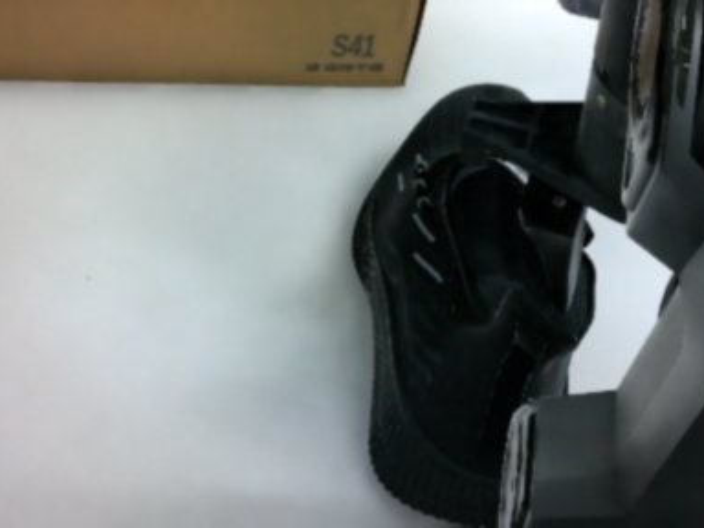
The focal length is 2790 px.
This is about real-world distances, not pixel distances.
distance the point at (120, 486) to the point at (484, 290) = 0.20 m.
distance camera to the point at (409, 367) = 1.18 m.
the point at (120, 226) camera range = 1.28 m.
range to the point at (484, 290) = 1.25 m.
